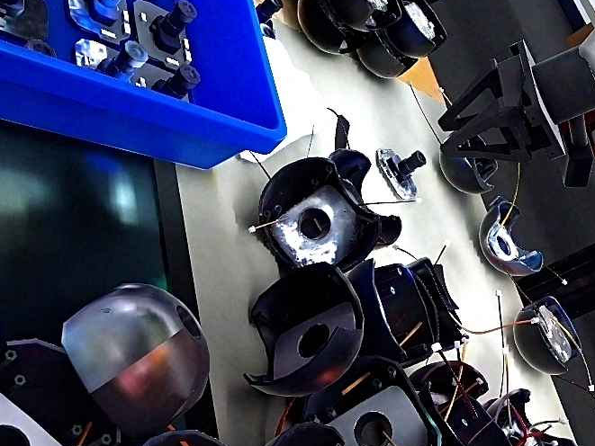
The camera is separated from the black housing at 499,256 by 69.4 cm.
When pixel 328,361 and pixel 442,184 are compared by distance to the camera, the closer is pixel 328,361.
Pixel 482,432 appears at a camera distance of 46.6 cm.
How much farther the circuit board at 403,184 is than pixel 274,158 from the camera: 12.2 cm.
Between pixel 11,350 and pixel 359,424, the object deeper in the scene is pixel 359,424.
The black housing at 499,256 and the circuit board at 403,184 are 14.1 cm apart.
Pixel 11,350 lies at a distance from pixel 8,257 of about 7.8 cm.
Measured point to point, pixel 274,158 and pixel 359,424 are 21.7 cm apart.
